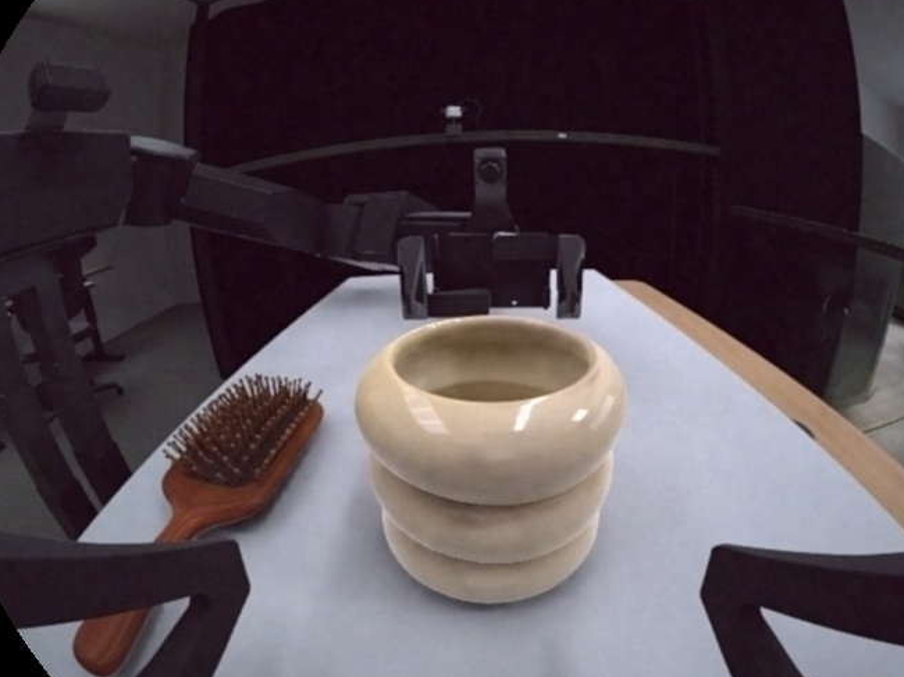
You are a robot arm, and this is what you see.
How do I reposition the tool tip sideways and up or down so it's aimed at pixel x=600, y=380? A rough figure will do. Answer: right 4 centimeters / up 3 centimeters
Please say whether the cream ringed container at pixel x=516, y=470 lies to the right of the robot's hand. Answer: yes
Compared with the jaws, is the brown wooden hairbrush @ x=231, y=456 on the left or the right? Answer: left
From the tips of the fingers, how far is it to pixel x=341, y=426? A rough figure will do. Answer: 23 centimeters
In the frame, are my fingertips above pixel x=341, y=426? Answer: no
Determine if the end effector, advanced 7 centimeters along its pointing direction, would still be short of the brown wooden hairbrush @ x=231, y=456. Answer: yes
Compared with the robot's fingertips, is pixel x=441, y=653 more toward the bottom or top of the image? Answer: bottom
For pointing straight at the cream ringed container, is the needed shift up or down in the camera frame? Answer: up
